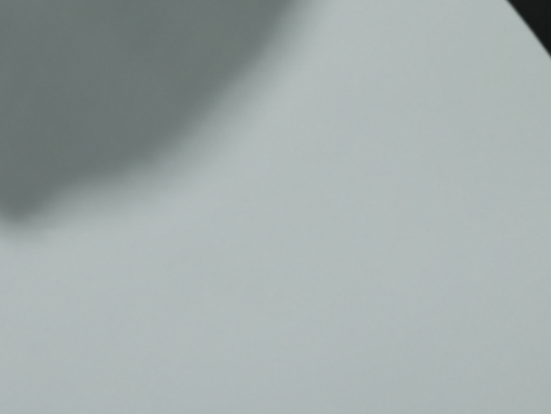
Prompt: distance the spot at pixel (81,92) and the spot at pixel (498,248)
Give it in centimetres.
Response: Just about 18 centimeters.

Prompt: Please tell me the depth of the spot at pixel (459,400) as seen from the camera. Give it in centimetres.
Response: I'd estimate 50 centimeters.

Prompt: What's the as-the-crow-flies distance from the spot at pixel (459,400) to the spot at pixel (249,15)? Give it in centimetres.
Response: 22 centimeters

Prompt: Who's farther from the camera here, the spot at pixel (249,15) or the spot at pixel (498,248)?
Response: The spot at pixel (498,248) is more distant.

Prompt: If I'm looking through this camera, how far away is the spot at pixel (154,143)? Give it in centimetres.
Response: Estimated at 41 centimeters.

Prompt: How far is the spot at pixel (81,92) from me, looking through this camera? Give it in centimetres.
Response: It's about 39 centimeters away.

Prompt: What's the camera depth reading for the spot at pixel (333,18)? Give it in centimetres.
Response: About 38 centimeters.

